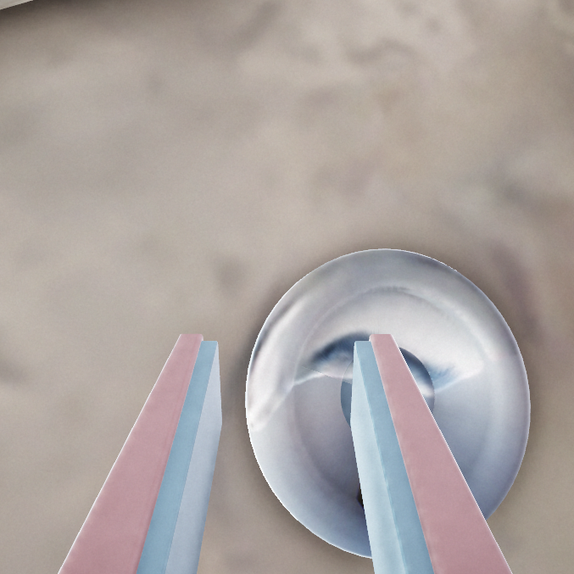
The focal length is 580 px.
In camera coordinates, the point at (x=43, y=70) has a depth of 16.4 centimetres.
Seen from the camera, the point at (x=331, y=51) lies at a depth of 18.9 centimetres.
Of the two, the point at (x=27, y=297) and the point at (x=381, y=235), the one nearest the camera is the point at (x=27, y=297).
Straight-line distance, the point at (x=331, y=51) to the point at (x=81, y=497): 15.3 centimetres.
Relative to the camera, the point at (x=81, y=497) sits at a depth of 14.8 centimetres.
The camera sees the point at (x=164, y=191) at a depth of 16.7 centimetres.
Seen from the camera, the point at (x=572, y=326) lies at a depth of 19.4 centimetres.
